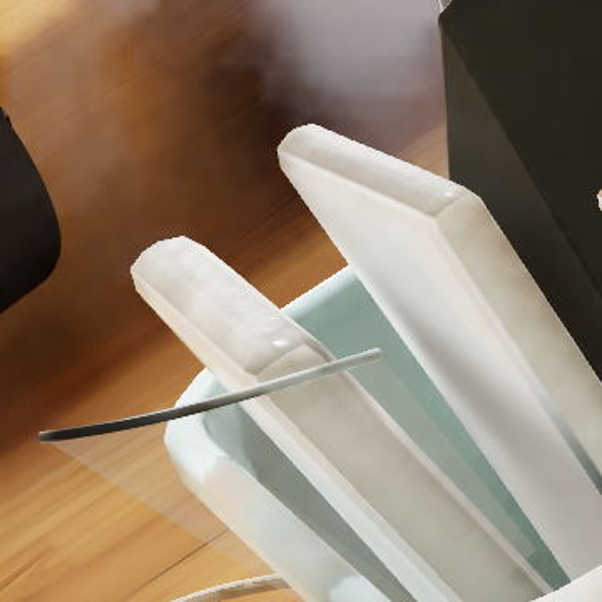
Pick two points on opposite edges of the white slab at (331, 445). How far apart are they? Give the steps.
Actual size ≈ 6.5 cm
Edges: (252, 573), (384, 361)
Apparent size = √((384 − 252)² + (573 − 361)²) = 250 px
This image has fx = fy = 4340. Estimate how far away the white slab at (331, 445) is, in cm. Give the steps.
Distance = focal length × actual size ÷ apparent size = 4340 × 6.5 ÷ 250 = 112.8 cm
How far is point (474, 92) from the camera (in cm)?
112.0
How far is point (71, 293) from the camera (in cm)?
206.3
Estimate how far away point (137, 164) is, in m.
2.197
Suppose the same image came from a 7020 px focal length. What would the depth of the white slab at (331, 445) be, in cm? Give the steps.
Distance = focal length × actual size ÷ apparent size = 7020 × 6.5 ÷ 250 = 182.5 cm
